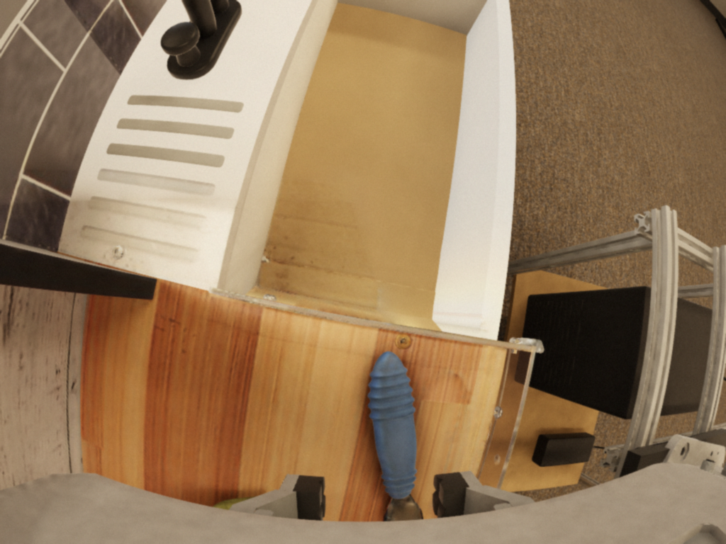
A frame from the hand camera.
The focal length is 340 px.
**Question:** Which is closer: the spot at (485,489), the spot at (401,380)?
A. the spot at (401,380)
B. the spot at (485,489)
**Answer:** B

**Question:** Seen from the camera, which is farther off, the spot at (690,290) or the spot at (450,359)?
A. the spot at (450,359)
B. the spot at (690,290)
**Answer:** B

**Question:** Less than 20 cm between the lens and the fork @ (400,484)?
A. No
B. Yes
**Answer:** B

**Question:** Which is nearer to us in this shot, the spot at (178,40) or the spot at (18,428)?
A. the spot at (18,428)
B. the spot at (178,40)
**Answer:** A

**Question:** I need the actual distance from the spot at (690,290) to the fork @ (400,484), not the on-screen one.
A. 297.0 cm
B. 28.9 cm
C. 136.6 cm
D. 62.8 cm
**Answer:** D

